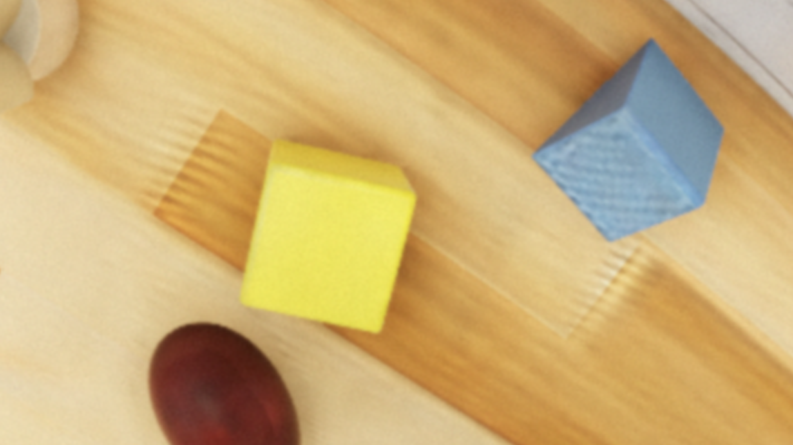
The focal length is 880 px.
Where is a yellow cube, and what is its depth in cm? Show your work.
Location: (311, 211)
Edges: (257, 221), (401, 253)
Apparent size = sqrt((401 - 257)^2 + (253 - 221)^2) = 148 px
True size: about 2.9 cm
Depth = focal length * true size / apparent size = 880 * 2.9 / 148 = 17.2 cm
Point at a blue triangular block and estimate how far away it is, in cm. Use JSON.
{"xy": [622, 133], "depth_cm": 17.4}
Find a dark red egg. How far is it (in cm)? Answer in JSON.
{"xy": [231, 410], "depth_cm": 19.7}
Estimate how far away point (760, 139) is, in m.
0.192
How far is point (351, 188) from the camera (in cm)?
16.7
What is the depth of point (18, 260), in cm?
20.1
